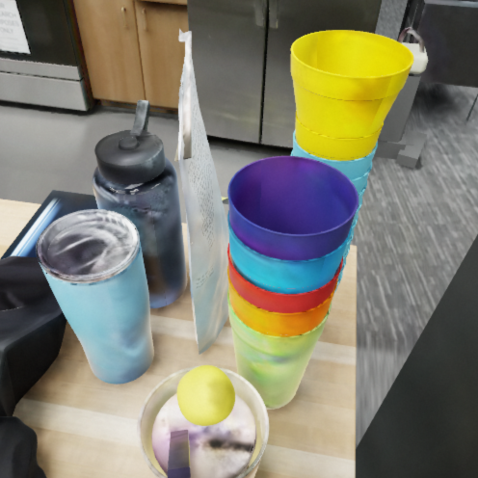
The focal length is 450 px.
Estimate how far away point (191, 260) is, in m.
0.40
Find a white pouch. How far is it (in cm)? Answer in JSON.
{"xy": [200, 211], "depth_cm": 39.3}
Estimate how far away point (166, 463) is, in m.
0.34
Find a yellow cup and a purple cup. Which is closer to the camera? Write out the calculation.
Yellow cup: pixel (331, 89), depth ≈ 30.6 cm
Purple cup: pixel (292, 190), depth ≈ 35.7 cm
Comparison: 30.6 < 35.7
Answer: yellow cup
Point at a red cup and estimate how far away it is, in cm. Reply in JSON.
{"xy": [297, 305], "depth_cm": 32.9}
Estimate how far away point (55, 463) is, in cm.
43.3
